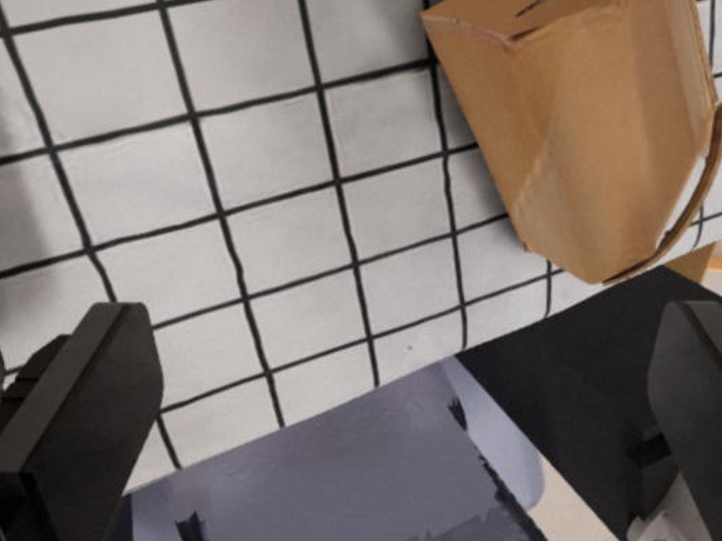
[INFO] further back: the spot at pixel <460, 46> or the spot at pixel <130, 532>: The spot at pixel <130, 532>
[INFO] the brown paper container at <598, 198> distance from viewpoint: 23.7cm
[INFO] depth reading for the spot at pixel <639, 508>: 41.0cm
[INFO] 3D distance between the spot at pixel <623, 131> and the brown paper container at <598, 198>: 2.8cm
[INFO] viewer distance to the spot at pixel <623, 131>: 21.9cm
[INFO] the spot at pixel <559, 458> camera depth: 55.0cm
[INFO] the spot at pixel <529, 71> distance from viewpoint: 20.4cm
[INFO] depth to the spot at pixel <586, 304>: 52.7cm
